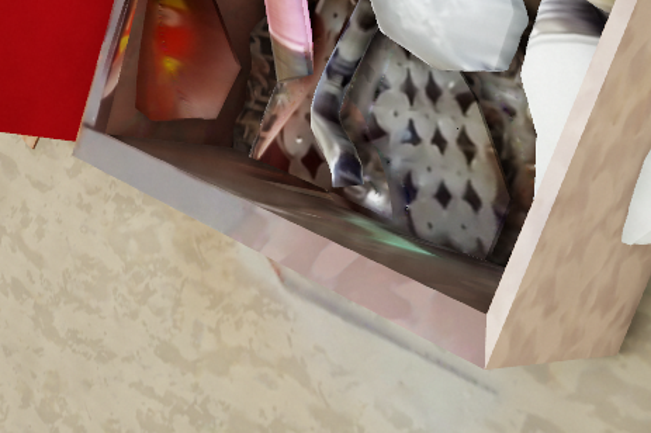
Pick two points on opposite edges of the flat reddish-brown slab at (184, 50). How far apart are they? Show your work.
True size ≈ 5.4 cm
Edge pixels: (140, 44), (237, 58)
Size in the image = √((237 − 140)² + (58 − 44)²) = 98 px
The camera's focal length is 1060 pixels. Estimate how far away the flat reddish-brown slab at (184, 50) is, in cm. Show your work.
Distance = focal length × true size / size in the image = 1060 × 5.4 / 98 = 58.4 cm
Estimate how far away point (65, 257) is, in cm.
78.5
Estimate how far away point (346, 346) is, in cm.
58.5
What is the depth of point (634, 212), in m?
0.43
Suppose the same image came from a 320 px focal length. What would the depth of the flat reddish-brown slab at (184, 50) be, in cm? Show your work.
Distance = focal length × true size / size in the image = 320 × 5.4 / 98 = 17.6 cm
